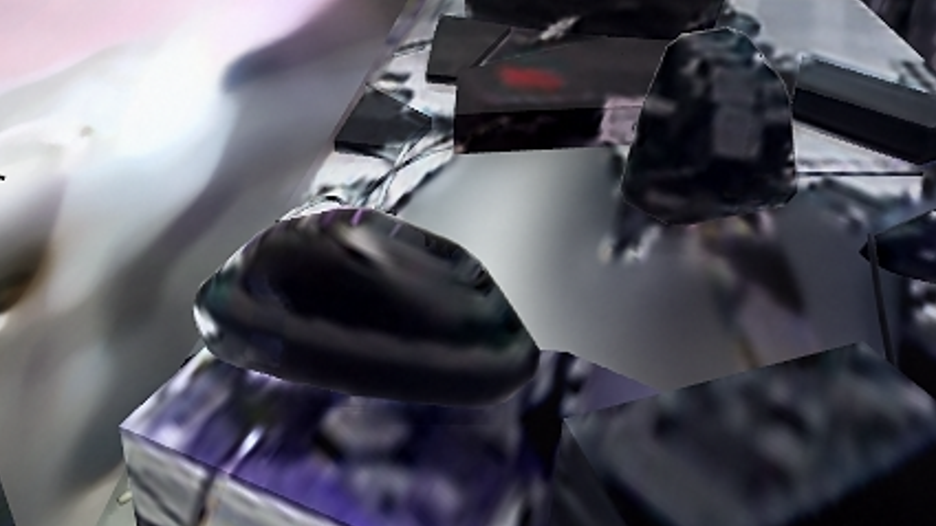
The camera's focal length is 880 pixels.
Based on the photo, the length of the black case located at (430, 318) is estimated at 4.8 in.
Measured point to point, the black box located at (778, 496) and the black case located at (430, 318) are 4.7 in apart.
